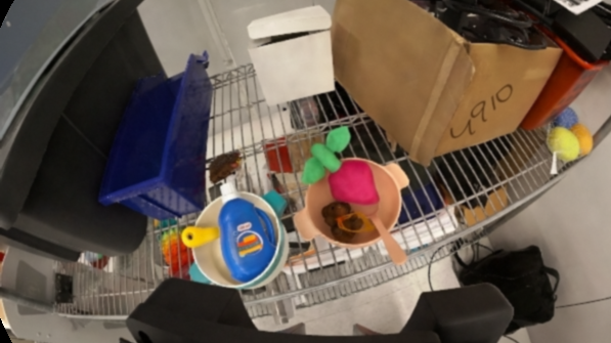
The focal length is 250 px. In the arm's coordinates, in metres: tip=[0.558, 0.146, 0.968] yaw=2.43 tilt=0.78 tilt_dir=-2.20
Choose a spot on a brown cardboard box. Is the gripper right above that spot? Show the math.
Brown cardboard box: pixel (421, 113)
Going straight down, the gripper lands at: (346, 306)
Error right in the picture ≈ 0.113 m
Error up in the picture ≈ 0.246 m
Picture right, in the arm's axes = (cos(yaw), sin(yaw)) = (cos(2.43), sin(2.43)) = (-0.757, 0.653)
Picture up, in the arm's axes = (-sin(yaw), cos(yaw)) = (-0.653, -0.757)
Move = error right × picture right + error up × picture up = 0.113 × (-0.757, 0.653) + 0.246 × (-0.653, -0.757) = (-0.246, -0.112) m
New position = tip + move = (0.558, 0.146) + (-0.246, -0.112) = (0.312, 0.034) m
Distance to move = √((-0.246)² + (-0.112)²) = 0.270 m
Lined up (within 0.02 m)? 0.270 ≥ 0.02, so no
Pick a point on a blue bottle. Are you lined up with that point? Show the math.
Blue bottle: pixel (251, 253)
Going straight down, the gripper lands at: (346, 306)
Error right in the picture ≈ -0.102 m
Error up in the picture ≈ 0.068 m
Picture right, in the arm's axes = (cos(yaw), sin(yaw)) = (cos(2.43), sin(2.43)) = (-0.757, 0.653)
Picture up, in the arm's axes = (-sin(yaw), cos(yaw)) = (-0.653, -0.757)
Move = error right × picture right + error up × picture up = -0.102 × (-0.757, 0.653) + 0.068 × (-0.653, -0.757) = (0.033, -0.118) m
New position = tip + move = (0.558, 0.146) + (0.033, -0.118) = (0.591, 0.028) m
Distance to move = √(0.033² + (-0.118)²) = 0.123 m
Lined up (within 0.02 m)? 0.123 ≥ 0.02, so no
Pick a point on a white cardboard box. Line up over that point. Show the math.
White cardboard box: pixel (296, 42)
Going straight down, the gripper lands at: (346, 306)
Error right in the picture ≈ -0.067 m
Error up in the picture ≈ 0.385 m
Picture right, in the arm's axes = (cos(yaw), sin(yaw)) = (cos(2.43), sin(2.43)) = (-0.757, 0.653)
Picture up, in the arm's axes = (-sin(yaw), cos(yaw)) = (-0.653, -0.757)
Move = error right × picture right + error up × picture up = -0.067 × (-0.757, 0.653) + 0.385 × (-0.653, -0.757) = (-0.201, -0.335) m
New position = tip + move = (0.558, 0.146) + (-0.201, -0.335) = (0.357, -0.189) m
Distance to move = √((-0.201)² + (-0.335)²) = 0.391 m
Lined up before the move (within 0.02 m)? 0.391 ≥ 0.02, so no
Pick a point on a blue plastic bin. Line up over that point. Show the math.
Blue plastic bin: pixel (156, 156)
Going straight down, the gripper lands at: (346, 306)
Error right in the picture ≈ -0.344 m
Error up in the picture ≈ 0.230 m
Picture right, in the arm's axes = (cos(yaw), sin(yaw)) = (cos(2.43), sin(2.43)) = (-0.757, 0.653)
Picture up, in the arm's axes = (-sin(yaw), cos(yaw)) = (-0.653, -0.757)
Move = error right × picture right + error up × picture up = -0.344 × (-0.757, 0.653) + 0.230 × (-0.653, -0.757) = (0.110, -0.399) m
New position = tip + move = (0.558, 0.146) + (0.110, -0.399) = (0.668, -0.253) m
Distance to move = √(0.110² + (-0.399)²) = 0.414 m
Lined up before the move (within 0.02 m)? 0.414 ≥ 0.02, so no
